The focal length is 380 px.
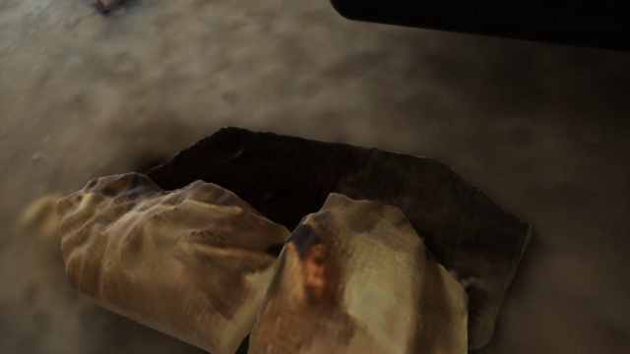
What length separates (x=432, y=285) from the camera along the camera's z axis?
204 millimetres

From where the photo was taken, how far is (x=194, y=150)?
33.4 centimetres

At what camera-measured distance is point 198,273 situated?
210mm

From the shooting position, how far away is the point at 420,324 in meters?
0.190

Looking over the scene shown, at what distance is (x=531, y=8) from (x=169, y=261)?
255 millimetres

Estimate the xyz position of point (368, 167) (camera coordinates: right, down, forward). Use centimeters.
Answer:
(4.0, -0.7, 28.9)

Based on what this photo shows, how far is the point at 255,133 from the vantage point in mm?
328

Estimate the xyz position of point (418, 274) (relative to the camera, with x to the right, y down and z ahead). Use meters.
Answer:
(0.054, 0.051, 0.201)

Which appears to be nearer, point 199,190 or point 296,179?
point 199,190

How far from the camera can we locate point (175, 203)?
0.246 meters

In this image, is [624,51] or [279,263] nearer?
[279,263]

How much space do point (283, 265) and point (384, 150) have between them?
13.6cm

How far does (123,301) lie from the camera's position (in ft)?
0.738

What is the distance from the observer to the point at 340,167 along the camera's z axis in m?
0.296

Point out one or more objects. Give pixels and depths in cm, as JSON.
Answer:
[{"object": "crumpled beige cloth", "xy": [324, 230], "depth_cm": 20.3}]

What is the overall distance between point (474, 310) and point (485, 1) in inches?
7.38

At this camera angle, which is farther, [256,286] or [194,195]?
[194,195]

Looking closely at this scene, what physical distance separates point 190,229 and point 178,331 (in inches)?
2.22
